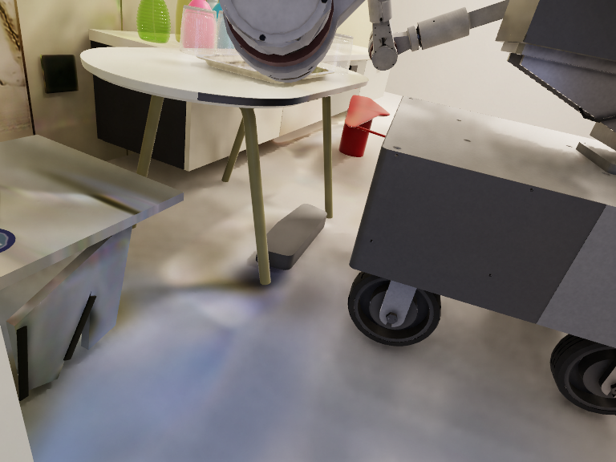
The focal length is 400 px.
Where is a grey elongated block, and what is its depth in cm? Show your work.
Position in the image: (304, 218)
Opposite edges: (277, 222), (307, 247)
Span in the image = sqrt((307 - 277)^2 + (247 - 222)^2) = 39 px
True span ≈ 10.2 cm
Depth = focal length * true span / span in the image = 400 * 10.2 / 39 = 104.6 cm
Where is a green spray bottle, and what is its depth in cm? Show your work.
Position in the image: (156, 22)
Opposite edges: (136, 21), (169, 21)
Span in the image = 169 - 136 = 33 px
True span ≈ 8.4 cm
Depth = focal length * true span / span in the image = 400 * 8.4 / 33 = 101.8 cm
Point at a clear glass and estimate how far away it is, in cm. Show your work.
Position in the image: (204, 28)
Opposite edges: (181, 29), (216, 31)
Span in the image = sqrt((216 - 181)^2 + (31 - 29)^2) = 35 px
True span ≈ 7.4 cm
Depth = focal length * true span / span in the image = 400 * 7.4 / 35 = 84.6 cm
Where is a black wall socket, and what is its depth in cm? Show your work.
Position in the image: (61, 78)
Opposite edges: (42, 74), (76, 71)
Span in the image = sqrt((76 - 42)^2 + (74 - 71)^2) = 34 px
True span ≈ 9.1 cm
Depth = focal length * true span / span in the image = 400 * 9.1 / 34 = 107.1 cm
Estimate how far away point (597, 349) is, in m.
0.65
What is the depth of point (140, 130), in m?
1.13
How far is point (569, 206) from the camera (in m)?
0.50
